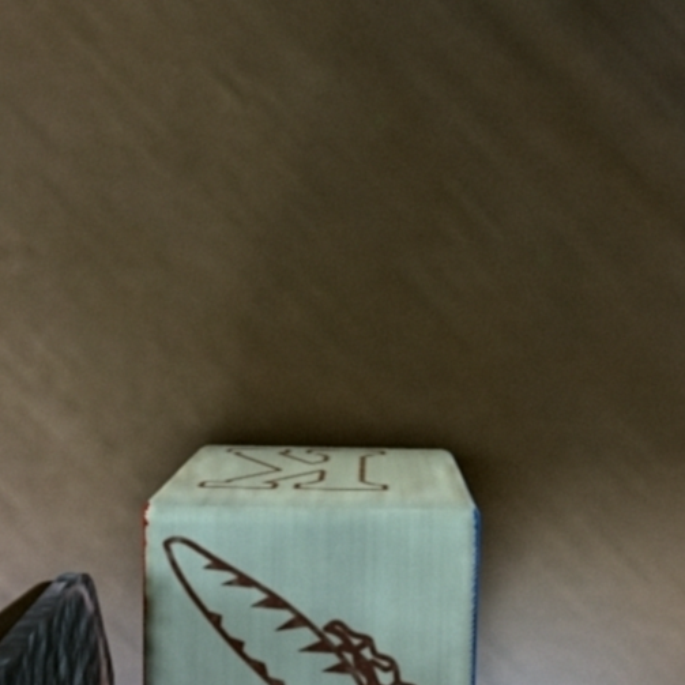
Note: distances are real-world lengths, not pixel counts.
pixel (x=514, y=662) to pixel (x=15, y=560) straight line	6 cm.
pixel (x=15, y=560) depth	12 cm.
distance from pixel (x=501, y=515) to pixel (x=403, y=405)	2 cm.
pixel (x=501, y=515) distance from viewpoint	12 cm.
range to pixel (x=112, y=413)	12 cm.
pixel (x=526, y=548) to pixel (x=112, y=413) straight line	5 cm.
pixel (x=147, y=297) camera range	12 cm.
